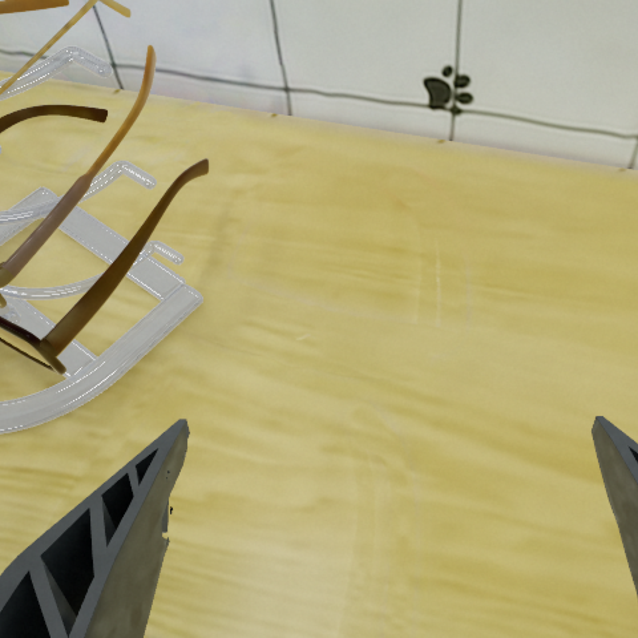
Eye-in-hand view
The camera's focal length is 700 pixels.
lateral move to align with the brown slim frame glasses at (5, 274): left: 0.15 m
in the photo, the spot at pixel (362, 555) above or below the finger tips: below
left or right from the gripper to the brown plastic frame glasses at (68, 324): left
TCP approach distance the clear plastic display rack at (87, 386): 0.16 m
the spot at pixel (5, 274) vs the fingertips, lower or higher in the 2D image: higher
